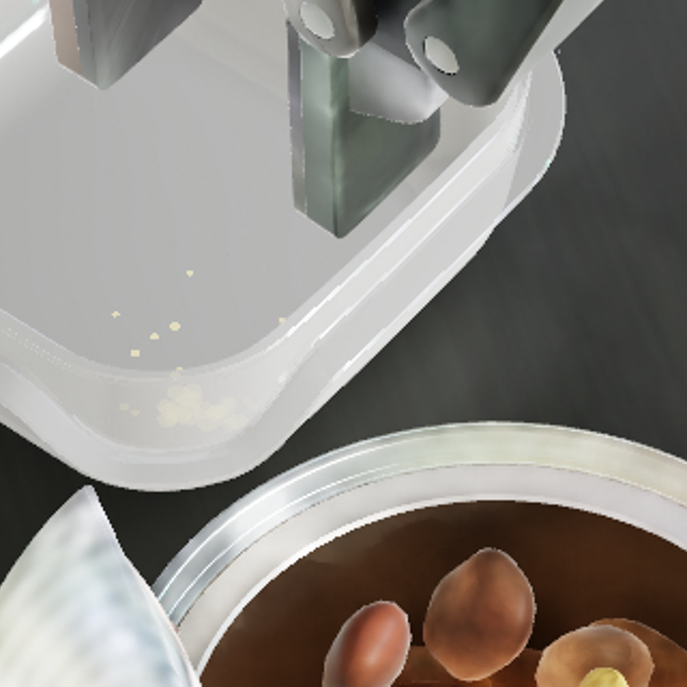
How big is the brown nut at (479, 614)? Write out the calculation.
Actual span ≈ 1.3 cm
Edges: (442, 577), (519, 654)
Apparent span = √((519 − 442)² + (654 − 577)²) = 109 px
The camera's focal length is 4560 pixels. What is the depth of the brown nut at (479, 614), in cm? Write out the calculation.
Distance = focal length × actual span / apparent span = 4560 × 1.3 / 109 = 54.4 cm
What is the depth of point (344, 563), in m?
0.516
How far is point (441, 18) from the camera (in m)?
0.513
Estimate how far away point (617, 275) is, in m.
0.599
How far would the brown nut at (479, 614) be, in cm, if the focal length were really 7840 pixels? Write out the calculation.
Distance = focal length × actual span / apparent span = 7840 × 1.3 / 109 = 93.5 cm
